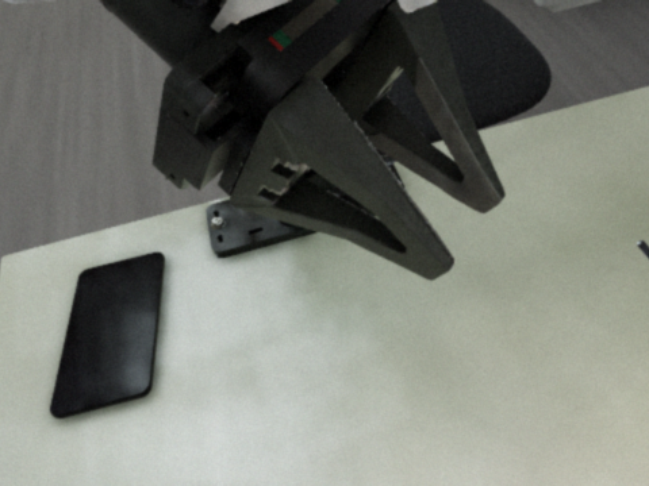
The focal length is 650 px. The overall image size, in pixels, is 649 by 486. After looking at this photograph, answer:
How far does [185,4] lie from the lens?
181 millimetres

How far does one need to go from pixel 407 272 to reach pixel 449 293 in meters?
0.045

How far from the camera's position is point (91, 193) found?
1862 mm

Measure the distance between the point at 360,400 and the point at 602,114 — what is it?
422 millimetres

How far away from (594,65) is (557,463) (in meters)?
1.743

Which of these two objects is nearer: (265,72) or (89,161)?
(265,72)

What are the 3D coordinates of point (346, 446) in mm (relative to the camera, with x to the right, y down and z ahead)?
(17, 154, 490)

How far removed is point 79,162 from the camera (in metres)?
1.964

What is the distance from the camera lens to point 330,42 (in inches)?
7.64

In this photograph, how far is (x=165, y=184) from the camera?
184.2cm

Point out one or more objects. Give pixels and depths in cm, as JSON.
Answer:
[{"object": "black phone", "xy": [115, 365], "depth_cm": 56.1}]

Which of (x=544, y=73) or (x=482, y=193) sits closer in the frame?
(x=482, y=193)

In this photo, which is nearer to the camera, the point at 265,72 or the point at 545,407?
the point at 265,72

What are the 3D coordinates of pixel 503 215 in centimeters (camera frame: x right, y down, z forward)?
(17.3, -2.7, 61.9)

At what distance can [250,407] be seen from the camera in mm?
525

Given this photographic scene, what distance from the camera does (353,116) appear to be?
0.256 meters

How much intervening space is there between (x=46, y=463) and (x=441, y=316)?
33.8 centimetres

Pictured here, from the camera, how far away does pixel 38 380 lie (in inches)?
22.59
